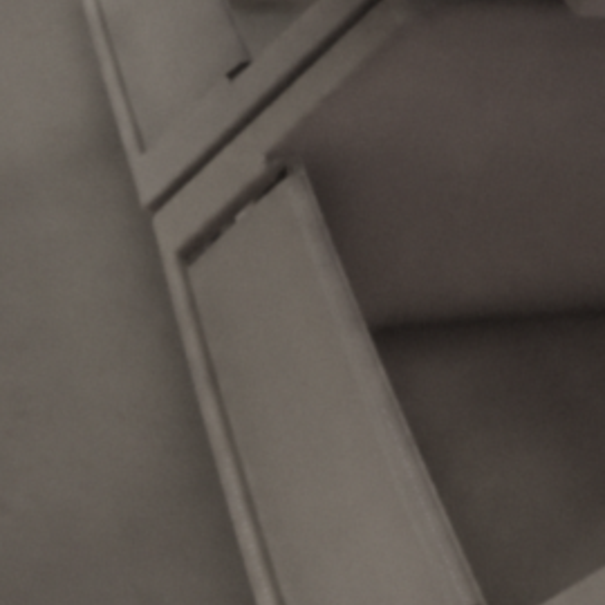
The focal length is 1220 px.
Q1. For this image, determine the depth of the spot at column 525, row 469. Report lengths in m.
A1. Its depth is about 0.236 meters.

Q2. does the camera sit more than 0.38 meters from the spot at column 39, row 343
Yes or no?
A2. No

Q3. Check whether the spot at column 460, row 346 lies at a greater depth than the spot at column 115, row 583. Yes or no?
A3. Yes

